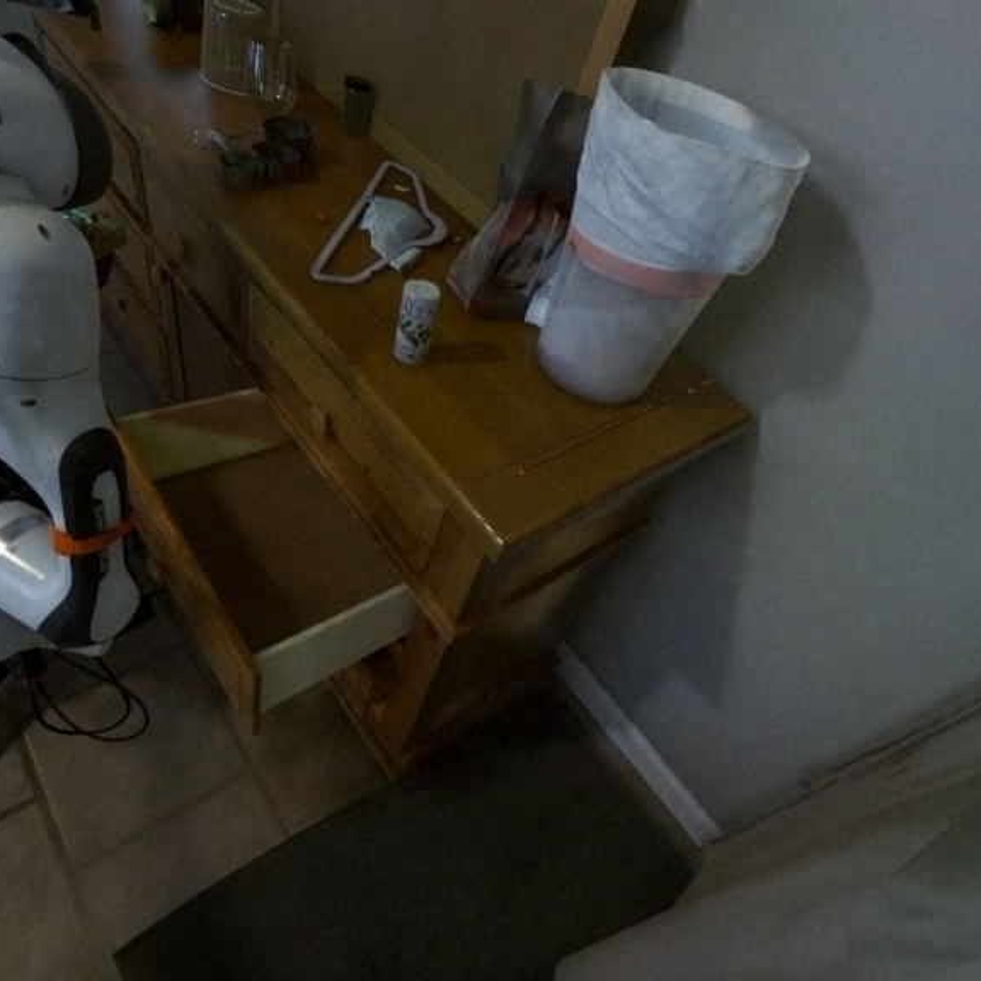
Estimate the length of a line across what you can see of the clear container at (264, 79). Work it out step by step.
Actual size ~ 8.4 cm
Edges: (243, 74), (294, 74)
Size in the image = 294 - 243 = 51 px
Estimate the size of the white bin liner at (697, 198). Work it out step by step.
Actual size ~ 21.3 cm
Edges: (582, 152), (776, 231)
Size in the image = sqrt((776 - 582)**2 + (231 - 152)**2) = 209 px
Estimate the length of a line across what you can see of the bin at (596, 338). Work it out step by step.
Actual size ~ 16.5 cm
Edges: (547, 307), (669, 355)
Size in the image = sqrt((669 - 547)**2 + (355 - 307)**2) = 131 px
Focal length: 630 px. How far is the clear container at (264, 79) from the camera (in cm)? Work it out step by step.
Distance from the camera = focal length * actual size / size in the image = 630 * 8.4 / 51 = 103.8 cm
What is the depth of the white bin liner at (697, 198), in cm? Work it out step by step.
Distance from the camera = focal length * actual size / size in the image = 630 * 21.3 / 209 = 64.2 cm
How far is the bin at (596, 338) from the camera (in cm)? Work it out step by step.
Distance from the camera = focal length * actual size / size in the image = 630 * 16.5 / 131 = 79.4 cm
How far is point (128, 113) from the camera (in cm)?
100.7
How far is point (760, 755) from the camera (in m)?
1.149
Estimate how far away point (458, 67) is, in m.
0.992
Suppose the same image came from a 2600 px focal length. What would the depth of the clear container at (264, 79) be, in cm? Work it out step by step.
Distance from the camera = focal length * actual size / size in the image = 2600 * 8.4 / 51 = 428.2 cm
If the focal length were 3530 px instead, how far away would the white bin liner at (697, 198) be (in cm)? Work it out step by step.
Distance from the camera = focal length * actual size / size in the image = 3530 * 21.3 / 209 = 359.8 cm
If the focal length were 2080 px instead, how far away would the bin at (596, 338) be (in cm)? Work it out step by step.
Distance from the camera = focal length * actual size / size in the image = 2080 * 16.5 / 131 = 262.0 cm
